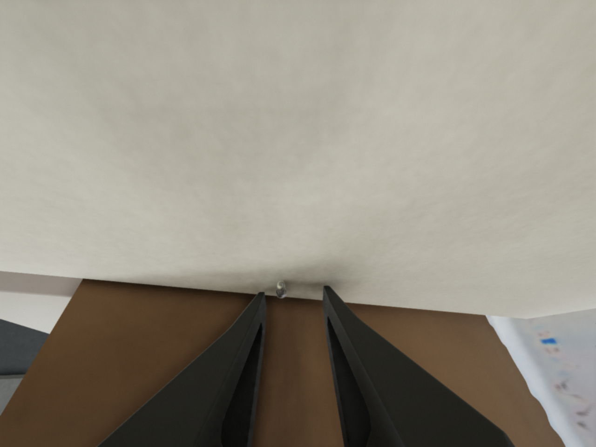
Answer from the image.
| distance from camera to pixel [125, 287] (centimeters) | 9.5 |
| front-most of pixel [185, 86], pixel [396, 255] | pixel [185, 86] |
| depth at pixel [241, 242] (centimeters) | 6.9 |
